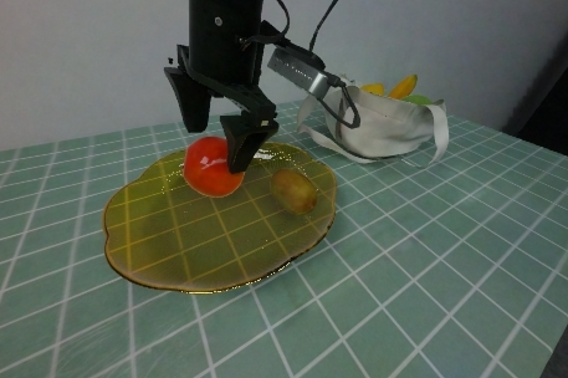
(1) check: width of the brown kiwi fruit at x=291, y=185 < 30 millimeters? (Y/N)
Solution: N.
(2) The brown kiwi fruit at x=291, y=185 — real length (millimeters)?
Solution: Roughly 64 millimeters at its longest.
